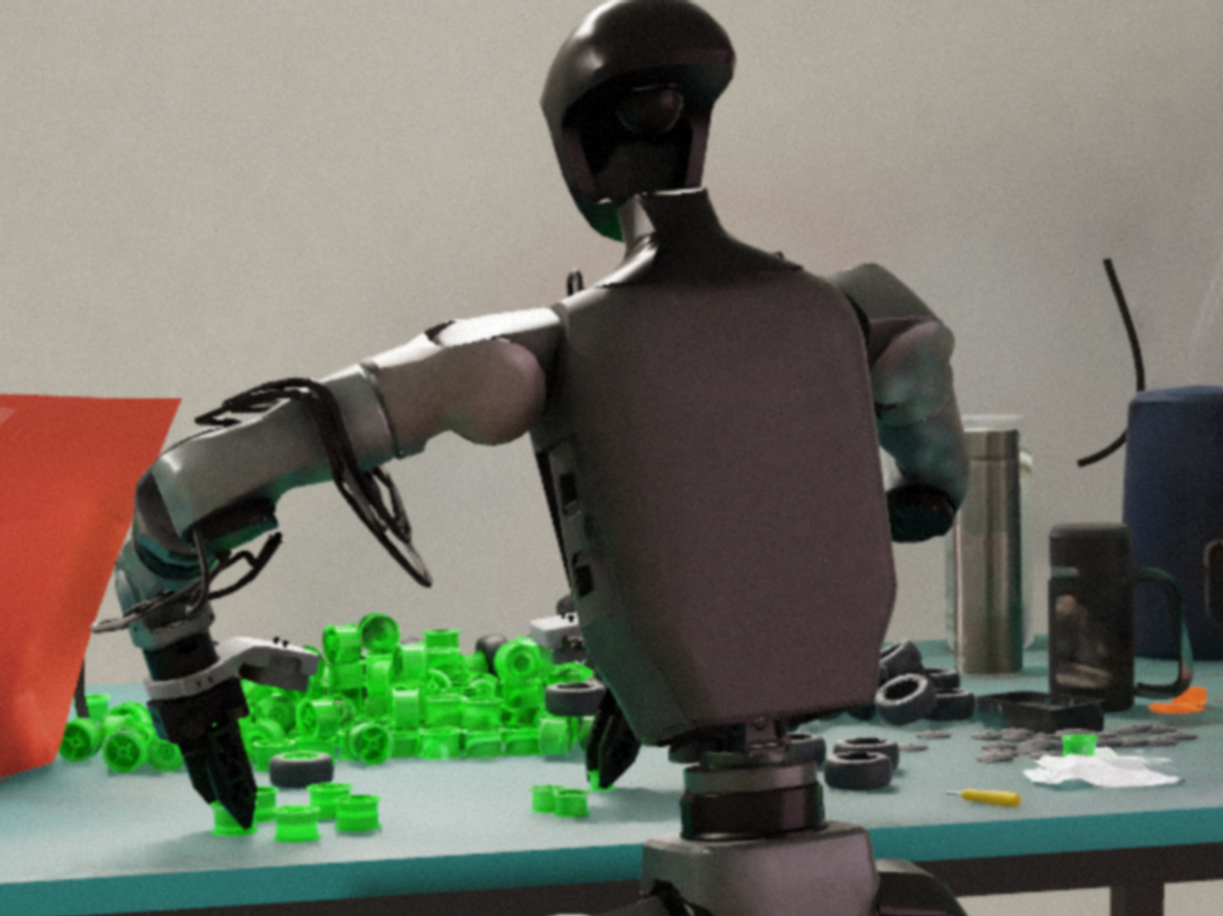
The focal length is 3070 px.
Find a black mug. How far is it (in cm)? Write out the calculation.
Location: (1100, 632)
Edge pixels: (1119, 569), (1121, 712)
Span in pixels = √((1121 − 1119)² + (712 − 569)²) = 143 px
True span ≈ 12.0 cm
Depth = focal length × true span / span in pixels = 3070 × 12.0 / 143 = 257.6 cm
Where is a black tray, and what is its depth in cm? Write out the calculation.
Location: (994, 709)
Edge pixels: (975, 704), (1103, 719)
Span in pixels = √((1103 − 975)² + (719 − 704)²) = 129 px
True span ≈ 11.0 cm
Depth = focal length × true span / span in pixels = 3070 × 11.0 / 129 = 261.8 cm
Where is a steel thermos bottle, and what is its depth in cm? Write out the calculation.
Location: (994, 599)
Edge pixels: (984, 427), (988, 675)
Span in pixels = √((988 − 984)² + (675 − 427)²) = 248 px
True span ≈ 22.5 cm
Depth = focal length × true span / span in pixels = 3070 × 22.5 / 248 = 278.5 cm
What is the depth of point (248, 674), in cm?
216.0
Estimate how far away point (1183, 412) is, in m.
2.81
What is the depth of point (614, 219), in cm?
201.4
